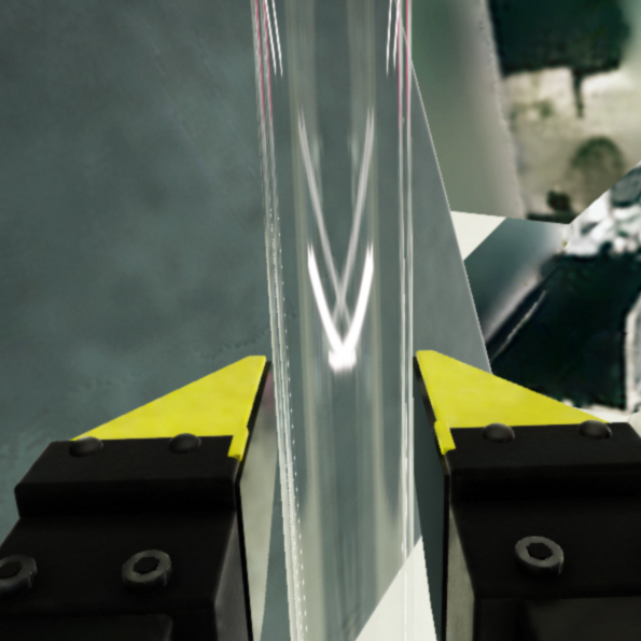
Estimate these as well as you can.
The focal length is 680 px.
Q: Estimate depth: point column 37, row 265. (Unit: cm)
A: The camera is 27 cm from point column 37, row 265.
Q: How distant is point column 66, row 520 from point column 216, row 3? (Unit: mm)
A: Around 298 mm.
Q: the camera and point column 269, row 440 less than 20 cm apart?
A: yes
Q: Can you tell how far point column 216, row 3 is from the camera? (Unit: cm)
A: The depth is 32 cm.
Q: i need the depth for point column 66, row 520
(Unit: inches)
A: 3 in, roughly.
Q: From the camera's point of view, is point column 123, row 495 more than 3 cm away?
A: yes
